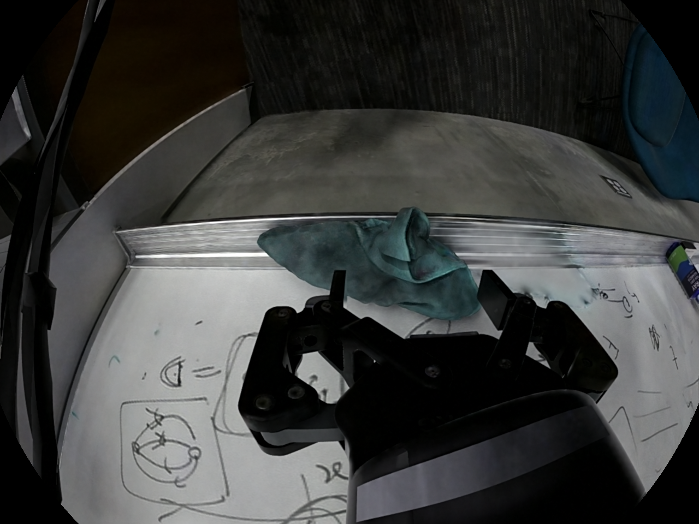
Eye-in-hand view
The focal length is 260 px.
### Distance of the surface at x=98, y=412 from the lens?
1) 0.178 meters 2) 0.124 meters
1

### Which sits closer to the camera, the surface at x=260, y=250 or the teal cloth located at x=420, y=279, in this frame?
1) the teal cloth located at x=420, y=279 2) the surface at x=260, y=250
1

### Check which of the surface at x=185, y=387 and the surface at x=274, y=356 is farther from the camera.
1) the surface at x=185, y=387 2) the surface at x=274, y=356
1

